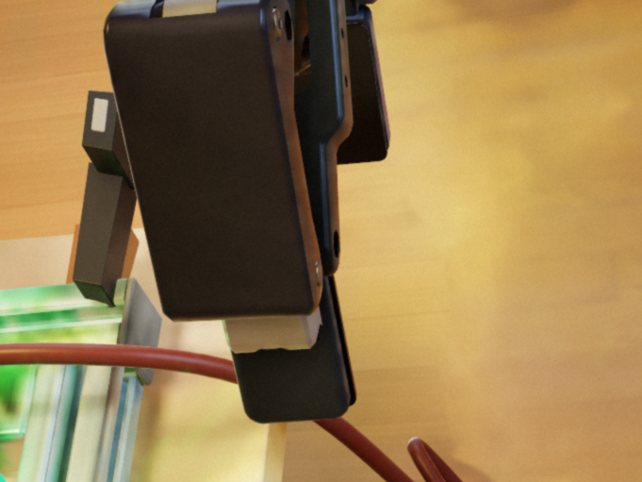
- Estimate depth: the spot at pixel 104,264. Answer in centimetres. No need to be exact. Format: JSON
- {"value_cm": 87}
- Which has the larger distance to the camera, the spot at pixel 108,123 or the spot at pixel 318,364? Format: JSON
- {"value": "spot at pixel 108,123"}
- I'm checking: the spot at pixel 150,221 further than 15 centimetres from the camera? Format: JSON
- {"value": true}
- If I'm looking through this camera, how far away is the spot at pixel 104,84, in centimetres? No need to be exact. Format: JSON
- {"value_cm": 203}
